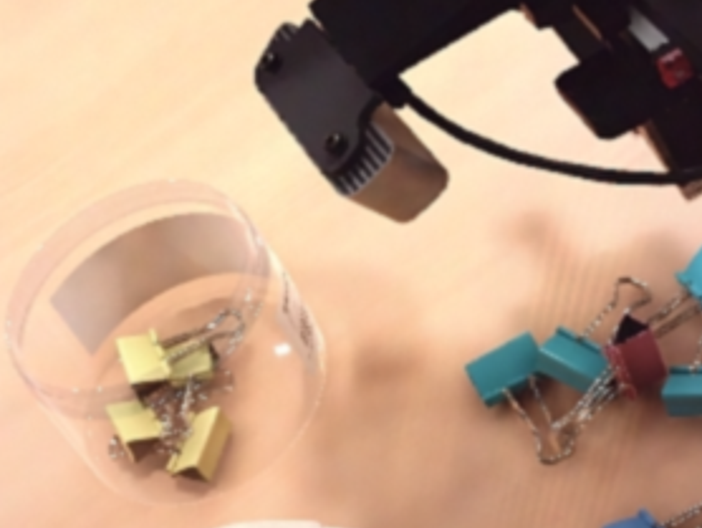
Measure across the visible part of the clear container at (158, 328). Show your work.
True size ≈ 11.8 cm
Endpoints: (70, 218), (269, 467)
Size in the image = √((269 − 70)² + (467 − 218)²) = 319 px
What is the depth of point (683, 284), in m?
0.571
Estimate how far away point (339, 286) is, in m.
0.647
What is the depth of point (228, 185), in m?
0.714
